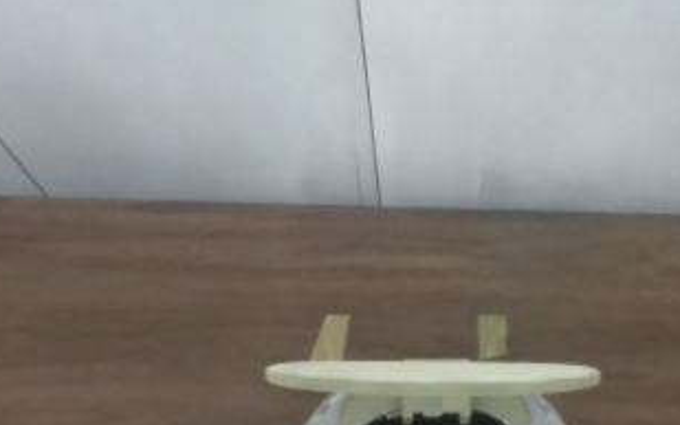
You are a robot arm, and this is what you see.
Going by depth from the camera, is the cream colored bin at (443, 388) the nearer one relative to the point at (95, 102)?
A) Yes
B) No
A
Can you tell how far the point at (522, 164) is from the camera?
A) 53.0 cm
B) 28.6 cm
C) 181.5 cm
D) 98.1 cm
A
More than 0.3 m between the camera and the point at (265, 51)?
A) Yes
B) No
A
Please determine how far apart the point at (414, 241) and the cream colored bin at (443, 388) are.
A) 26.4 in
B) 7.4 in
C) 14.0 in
C
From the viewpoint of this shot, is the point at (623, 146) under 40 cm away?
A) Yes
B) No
B
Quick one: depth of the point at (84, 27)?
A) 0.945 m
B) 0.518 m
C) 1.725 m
B
